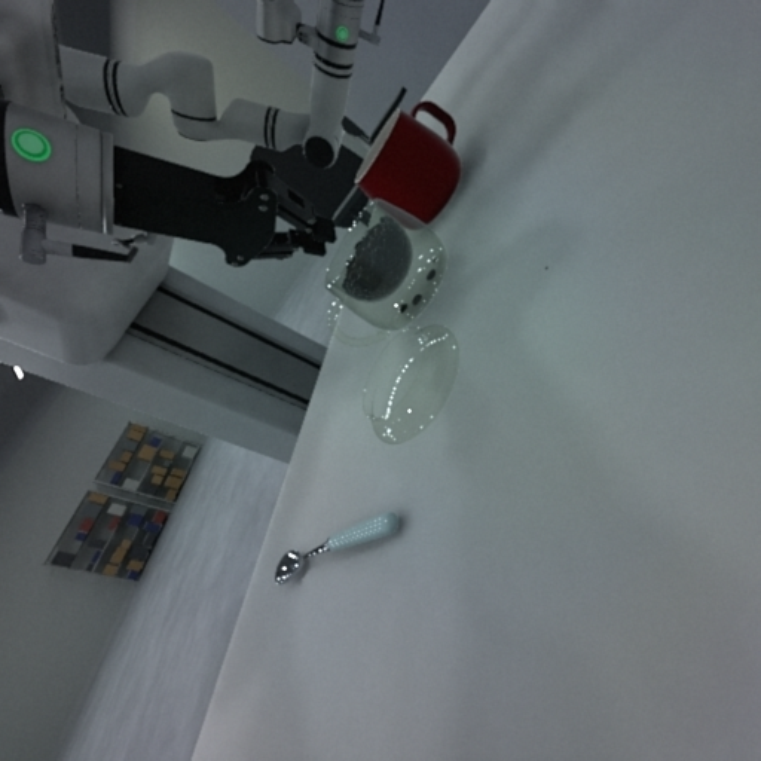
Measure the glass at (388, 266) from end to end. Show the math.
Physical size ≈ 12.1 cm
Endpoints: (340, 340), (420, 219)
Size in pixels = √((420 - 340)² + (340 - 219)²) = 145 px
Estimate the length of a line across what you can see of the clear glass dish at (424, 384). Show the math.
Physical size ≈ 8.8 cm
Endpoints: (382, 439), (439, 324)
Size in pixels = √((439 - 382)² + (439 - 324)²) = 128 px
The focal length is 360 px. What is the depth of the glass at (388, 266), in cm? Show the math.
Distance from the camera = focal length × physical size / size in pixels = 360 × 12.1 / 145 = 30.0 cm
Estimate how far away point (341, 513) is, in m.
0.277
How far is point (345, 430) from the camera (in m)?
0.340
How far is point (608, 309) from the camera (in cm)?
15.9
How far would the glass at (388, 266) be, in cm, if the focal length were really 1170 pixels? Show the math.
Distance from the camera = focal length × physical size / size in pixels = 1170 × 12.1 / 145 = 97.6 cm
